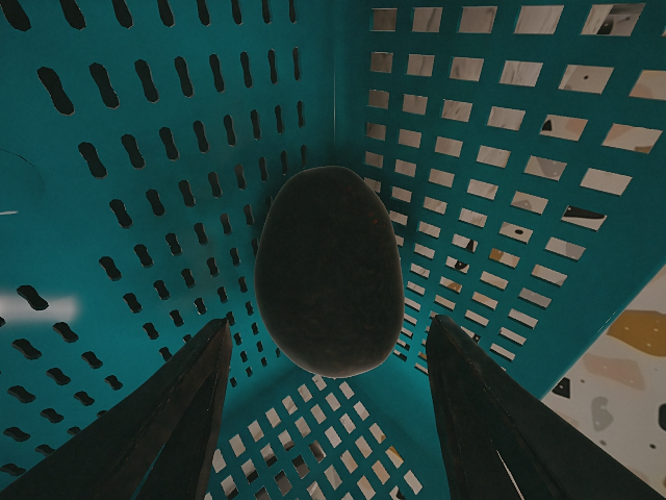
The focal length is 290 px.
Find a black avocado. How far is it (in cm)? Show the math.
Pixel: (304, 300)
Opposite edges: (312, 168), (341, 378)
Size in the image = √((341 − 312)² + (378 − 168)²) = 212 px
True size ≈ 7.9 cm
Depth = focal length × true size ÷ size in the image = 290 × 7.9 ÷ 212 = 10.8 cm
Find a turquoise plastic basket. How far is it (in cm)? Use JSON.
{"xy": [63, 263], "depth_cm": 7.9}
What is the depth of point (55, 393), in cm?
9.5
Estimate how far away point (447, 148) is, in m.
0.186
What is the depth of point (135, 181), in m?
0.081
